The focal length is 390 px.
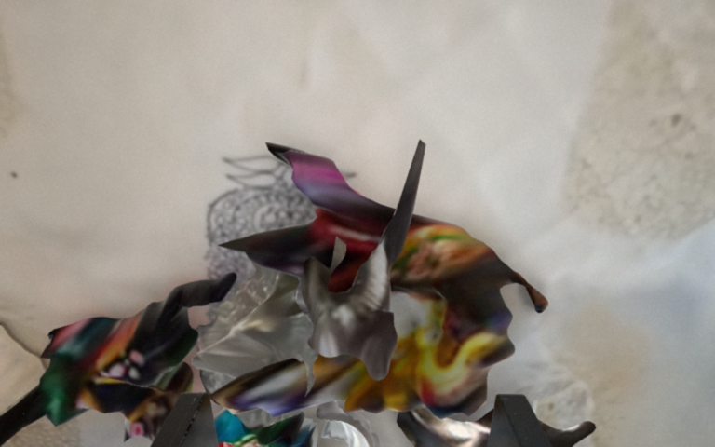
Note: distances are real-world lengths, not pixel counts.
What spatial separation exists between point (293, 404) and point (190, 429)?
0.091 m

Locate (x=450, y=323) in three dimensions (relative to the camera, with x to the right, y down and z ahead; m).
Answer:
(0.039, 0.042, 0.162)

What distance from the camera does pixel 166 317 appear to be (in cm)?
17.8

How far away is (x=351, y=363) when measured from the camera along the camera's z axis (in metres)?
0.191

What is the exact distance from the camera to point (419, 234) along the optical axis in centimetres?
16.7

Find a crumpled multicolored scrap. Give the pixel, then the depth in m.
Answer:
[131, 369], 0.182 m

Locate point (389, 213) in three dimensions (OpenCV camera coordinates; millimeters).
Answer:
(13, -4, 156)

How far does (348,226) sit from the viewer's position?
0.519 feet

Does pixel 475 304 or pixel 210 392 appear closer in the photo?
pixel 475 304

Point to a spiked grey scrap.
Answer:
[364,307]

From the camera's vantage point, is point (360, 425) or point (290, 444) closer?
point (360, 425)

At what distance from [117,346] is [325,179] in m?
0.138

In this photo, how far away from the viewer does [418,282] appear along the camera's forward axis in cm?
16.3

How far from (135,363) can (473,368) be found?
0.155 m

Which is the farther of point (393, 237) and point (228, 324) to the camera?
point (228, 324)

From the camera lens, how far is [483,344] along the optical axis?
16.5 cm

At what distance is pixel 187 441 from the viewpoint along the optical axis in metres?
0.087

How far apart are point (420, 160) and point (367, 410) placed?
0.399 ft

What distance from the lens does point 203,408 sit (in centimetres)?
9.6
